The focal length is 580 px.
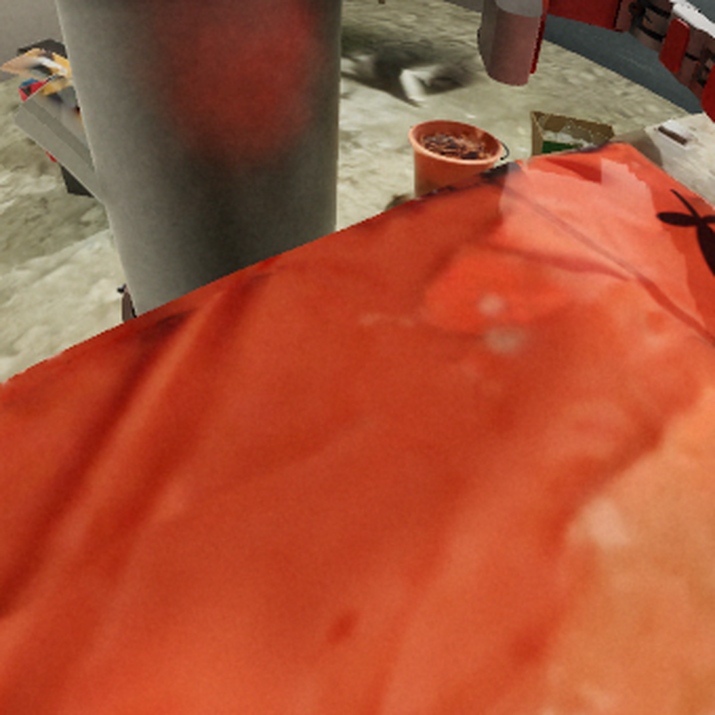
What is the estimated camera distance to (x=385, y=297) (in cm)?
21.5

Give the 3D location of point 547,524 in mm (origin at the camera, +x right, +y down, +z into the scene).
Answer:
(56, 47, 158)

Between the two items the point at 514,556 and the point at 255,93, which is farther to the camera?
the point at 255,93

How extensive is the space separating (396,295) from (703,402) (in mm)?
125

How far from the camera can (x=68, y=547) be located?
0.135 meters

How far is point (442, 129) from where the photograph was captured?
6.063 ft

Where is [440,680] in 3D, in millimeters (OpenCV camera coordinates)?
(22, 79, 126)

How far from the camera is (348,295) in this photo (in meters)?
0.214

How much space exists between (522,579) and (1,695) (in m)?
0.144

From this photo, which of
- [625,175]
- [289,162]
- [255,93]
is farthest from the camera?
[625,175]

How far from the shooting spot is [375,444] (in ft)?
0.561

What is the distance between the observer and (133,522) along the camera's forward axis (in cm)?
14.5

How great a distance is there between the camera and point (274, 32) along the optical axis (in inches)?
8.21

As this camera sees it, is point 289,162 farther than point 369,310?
Yes

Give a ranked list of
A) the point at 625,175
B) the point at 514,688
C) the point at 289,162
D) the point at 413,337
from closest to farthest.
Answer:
1. the point at 514,688
2. the point at 413,337
3. the point at 289,162
4. the point at 625,175

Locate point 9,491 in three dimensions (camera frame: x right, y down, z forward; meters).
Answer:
(-0.102, 0.038, 0.145)

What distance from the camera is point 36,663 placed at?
0.378 ft

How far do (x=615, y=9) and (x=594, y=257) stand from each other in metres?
0.217

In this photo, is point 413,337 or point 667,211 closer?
point 413,337

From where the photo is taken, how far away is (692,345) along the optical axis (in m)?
0.213

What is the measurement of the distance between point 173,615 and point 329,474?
0.194 ft

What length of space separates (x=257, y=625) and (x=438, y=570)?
0.163 feet

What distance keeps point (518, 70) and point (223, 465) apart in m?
0.203
